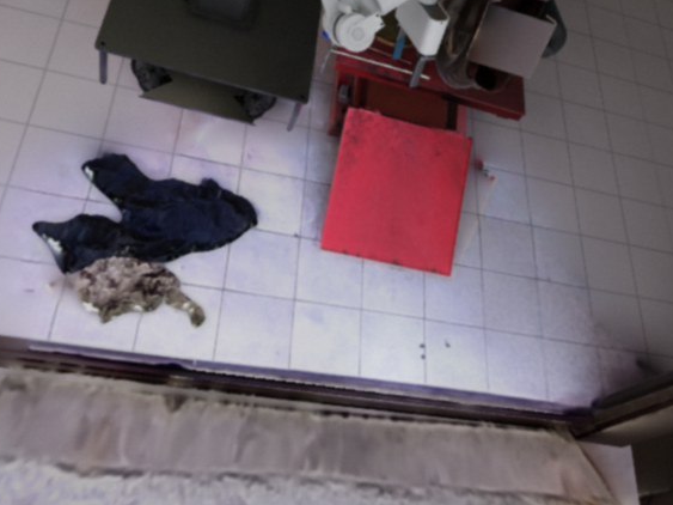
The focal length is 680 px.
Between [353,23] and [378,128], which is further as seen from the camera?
[378,128]

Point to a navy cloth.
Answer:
(155, 226)

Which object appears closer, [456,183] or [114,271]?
[114,271]

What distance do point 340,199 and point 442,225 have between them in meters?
0.340

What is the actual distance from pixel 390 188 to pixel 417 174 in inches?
4.06

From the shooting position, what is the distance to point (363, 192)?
2052 millimetres

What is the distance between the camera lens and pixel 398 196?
2.078 meters

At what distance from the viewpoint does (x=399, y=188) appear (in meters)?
2.081

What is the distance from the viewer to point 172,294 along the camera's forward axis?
181.3 cm

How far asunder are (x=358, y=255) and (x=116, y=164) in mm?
738

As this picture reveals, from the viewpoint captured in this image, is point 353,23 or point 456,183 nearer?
point 353,23

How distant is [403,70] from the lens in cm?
195.6

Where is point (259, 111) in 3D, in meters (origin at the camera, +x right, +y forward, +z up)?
(-0.238, 2.095, 0.437)

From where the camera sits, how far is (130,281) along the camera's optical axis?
1.779 meters

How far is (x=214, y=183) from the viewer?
1.975m

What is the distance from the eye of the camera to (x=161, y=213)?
6.120 feet

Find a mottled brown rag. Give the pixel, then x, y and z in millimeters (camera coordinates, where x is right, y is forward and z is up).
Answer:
(97, 294), at (-611, 1764, -107)

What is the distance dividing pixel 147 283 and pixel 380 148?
0.793m

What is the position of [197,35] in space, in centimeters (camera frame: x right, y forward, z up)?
(-38.1, 184.7, 59.6)

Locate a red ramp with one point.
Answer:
[366, 218]
